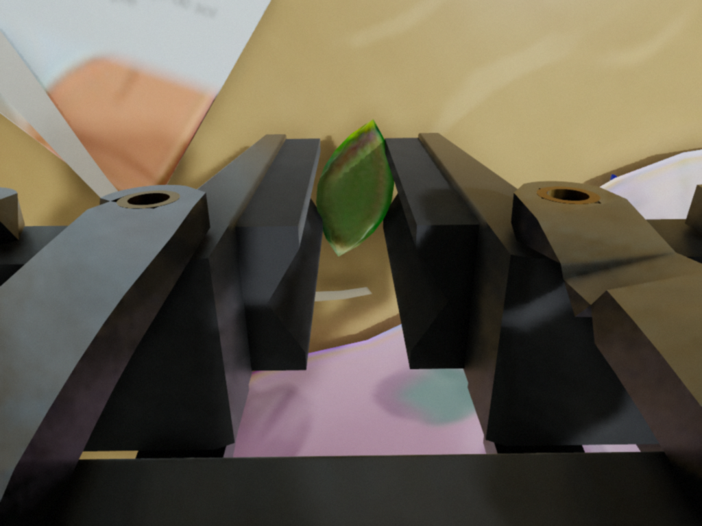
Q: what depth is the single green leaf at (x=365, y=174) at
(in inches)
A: 4.3 in.
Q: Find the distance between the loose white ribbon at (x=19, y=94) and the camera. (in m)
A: 0.108 m.
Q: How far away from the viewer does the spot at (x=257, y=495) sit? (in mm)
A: 23 mm.
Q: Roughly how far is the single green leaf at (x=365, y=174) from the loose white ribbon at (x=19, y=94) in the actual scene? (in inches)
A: 3.0 in.
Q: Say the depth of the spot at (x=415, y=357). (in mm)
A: 67 mm.
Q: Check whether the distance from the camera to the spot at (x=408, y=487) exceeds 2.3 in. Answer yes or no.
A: No.
